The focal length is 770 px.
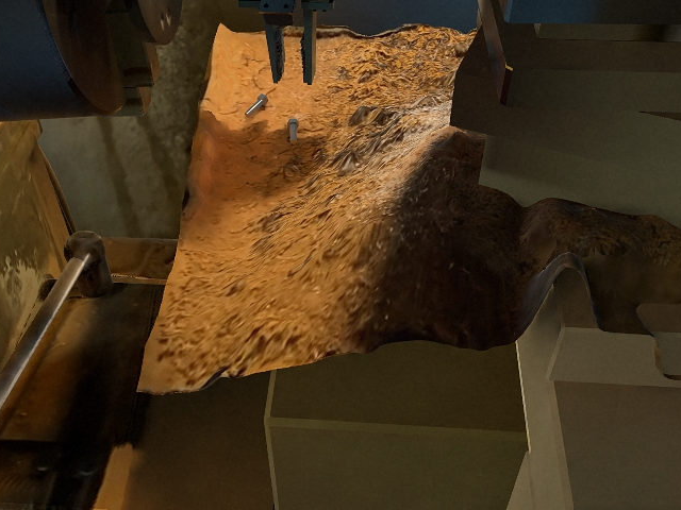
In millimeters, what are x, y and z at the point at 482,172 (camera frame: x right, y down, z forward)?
(97, -56, 530)

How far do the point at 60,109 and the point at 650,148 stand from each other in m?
0.383

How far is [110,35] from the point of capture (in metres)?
0.558

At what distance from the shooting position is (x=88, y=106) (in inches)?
20.49

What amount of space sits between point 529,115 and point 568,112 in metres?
0.024

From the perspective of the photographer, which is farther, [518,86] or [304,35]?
[304,35]

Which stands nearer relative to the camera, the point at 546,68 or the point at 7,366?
the point at 546,68

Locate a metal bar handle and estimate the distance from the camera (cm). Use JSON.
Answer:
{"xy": [80, 264], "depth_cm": 86.5}

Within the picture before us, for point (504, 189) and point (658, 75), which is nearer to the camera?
point (658, 75)

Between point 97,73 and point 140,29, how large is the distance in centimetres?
4.8

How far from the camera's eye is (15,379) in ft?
2.478

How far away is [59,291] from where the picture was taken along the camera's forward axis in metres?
0.831

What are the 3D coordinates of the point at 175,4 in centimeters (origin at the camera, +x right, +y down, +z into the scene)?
(-12.4, -18.8, 57.5)

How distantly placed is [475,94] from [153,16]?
224 millimetres

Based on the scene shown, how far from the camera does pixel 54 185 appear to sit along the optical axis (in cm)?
124.7

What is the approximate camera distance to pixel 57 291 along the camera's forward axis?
2.725ft

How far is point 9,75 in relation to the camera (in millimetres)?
480

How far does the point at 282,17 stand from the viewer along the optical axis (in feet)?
2.032
